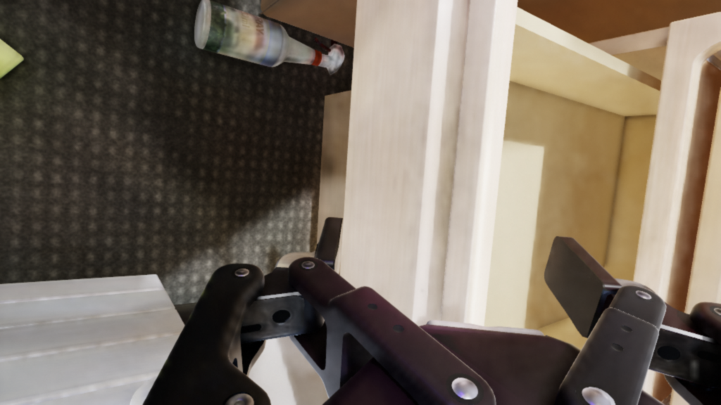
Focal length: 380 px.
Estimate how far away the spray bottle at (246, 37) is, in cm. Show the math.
Actual size ≈ 29.8 cm
Endpoints: (195, 21), (339, 67)
Apparent size = sqrt((339 - 195)^2 + (67 - 21)^2) = 151 px
Distance from the camera = focal length * actual size / apparent size = 380 * 29.8 / 151 = 75.0 cm
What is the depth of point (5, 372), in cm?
30.4
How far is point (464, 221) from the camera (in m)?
0.222
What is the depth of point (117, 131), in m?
0.669
